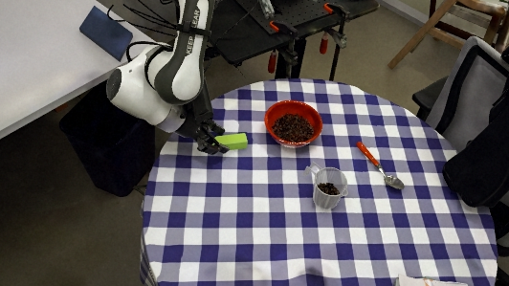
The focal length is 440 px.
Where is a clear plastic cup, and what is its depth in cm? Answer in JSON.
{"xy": [336, 178], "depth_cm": 112.1}
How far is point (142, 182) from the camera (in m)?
1.961
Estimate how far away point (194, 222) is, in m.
1.058
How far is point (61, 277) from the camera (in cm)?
165.6
